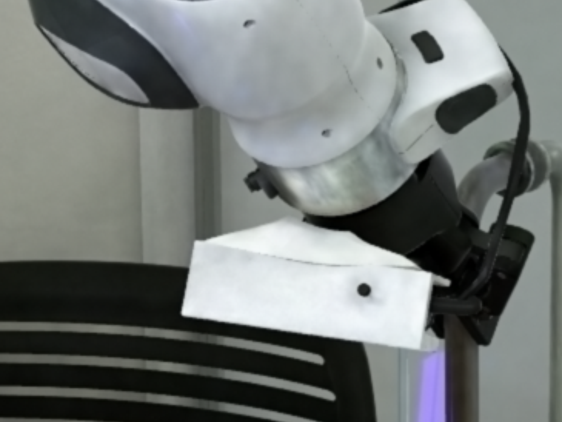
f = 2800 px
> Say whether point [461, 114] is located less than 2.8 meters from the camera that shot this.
Yep.
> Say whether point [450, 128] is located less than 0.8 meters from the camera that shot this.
Nope.
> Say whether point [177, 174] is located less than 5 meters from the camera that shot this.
Yep.
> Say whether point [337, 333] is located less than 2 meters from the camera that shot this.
Yep.
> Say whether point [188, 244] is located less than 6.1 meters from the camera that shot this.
Yep.
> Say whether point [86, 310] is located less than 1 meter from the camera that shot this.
Nope.
